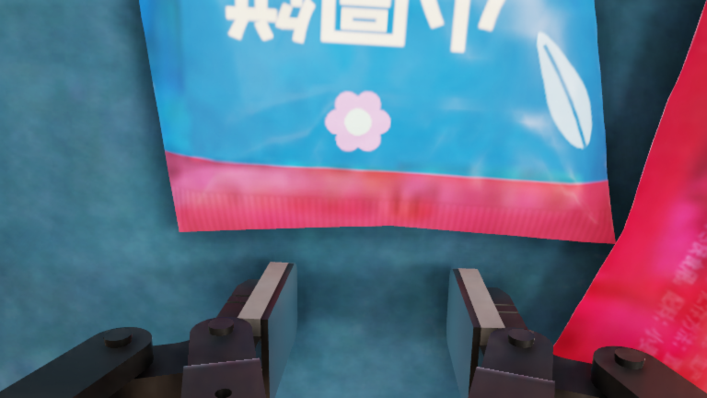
I'd like the distance from the camera to the point at (x=361, y=23). Write numbers in words.

Five inches.

How far away does the point at (x=159, y=22) sit from the point where this was shot? Write numbers in words.

Five inches.

Answer this for the image: the point at (x=564, y=379) closer to the camera than the point at (x=452, y=97)?

Yes.

The point at (x=655, y=375) and the point at (x=339, y=184): which of them is farther from the lens?

The point at (x=339, y=184).

Find the distance between the point at (x=655, y=375) and the point at (x=361, y=23). Write numbers in words.

Four inches.

Estimate depth: the point at (x=487, y=313). Write numbers in words.

Five inches.

